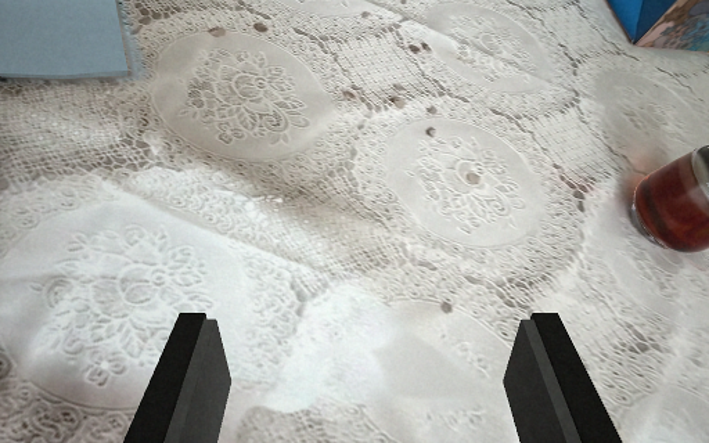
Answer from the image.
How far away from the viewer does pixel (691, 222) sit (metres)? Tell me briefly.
Approximately 0.299m.
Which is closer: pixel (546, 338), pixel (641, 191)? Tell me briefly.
Pixel (546, 338), by the look of it.
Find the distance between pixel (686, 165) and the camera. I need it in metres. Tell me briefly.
I'd say 0.300m.
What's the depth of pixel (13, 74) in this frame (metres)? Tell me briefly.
Approximately 0.254m.
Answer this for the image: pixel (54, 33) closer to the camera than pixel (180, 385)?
no
